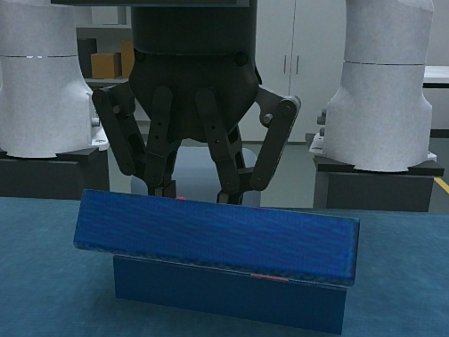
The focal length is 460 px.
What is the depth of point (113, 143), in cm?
30.7
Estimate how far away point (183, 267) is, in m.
0.311
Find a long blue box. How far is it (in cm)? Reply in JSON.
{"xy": [191, 239], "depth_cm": 25.5}
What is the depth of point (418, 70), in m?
0.612
